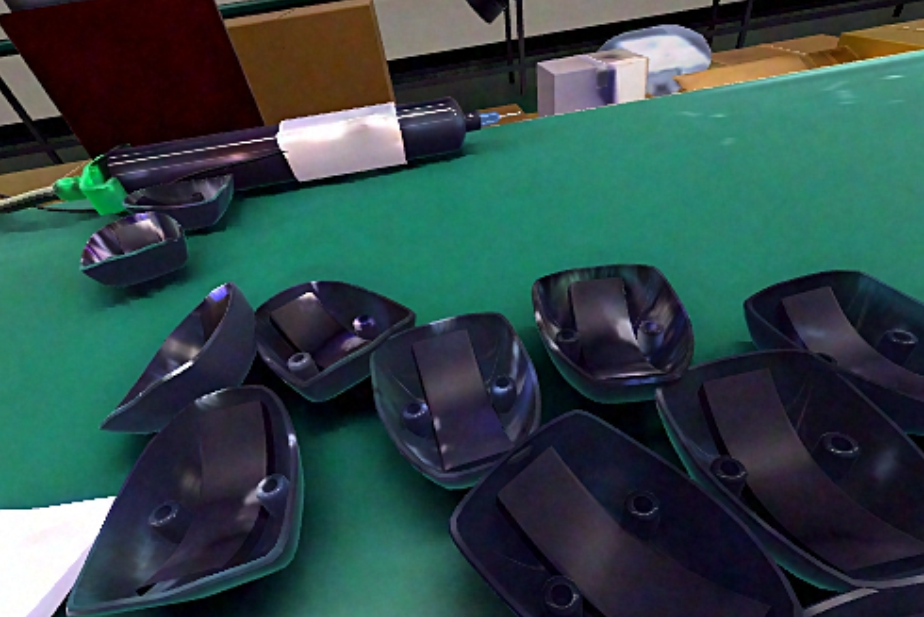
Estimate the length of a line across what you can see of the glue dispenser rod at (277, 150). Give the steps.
True span ≈ 21.8 cm
Edge pixels: (54, 193), (478, 113)
Span in the image = √((478 - 54)² + (193 - 113)²) = 431 px
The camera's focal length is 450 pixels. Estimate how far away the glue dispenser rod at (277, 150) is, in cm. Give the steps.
Distance from the camera = focal length × true span / span in the image = 450 × 21.8 / 431 = 22.8 cm
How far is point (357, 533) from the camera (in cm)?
8.7
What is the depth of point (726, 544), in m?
0.07
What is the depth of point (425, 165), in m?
0.24
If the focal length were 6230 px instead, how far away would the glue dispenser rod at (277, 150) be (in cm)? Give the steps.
Distance from the camera = focal length × true span / span in the image = 6230 × 21.8 / 431 = 315.1 cm
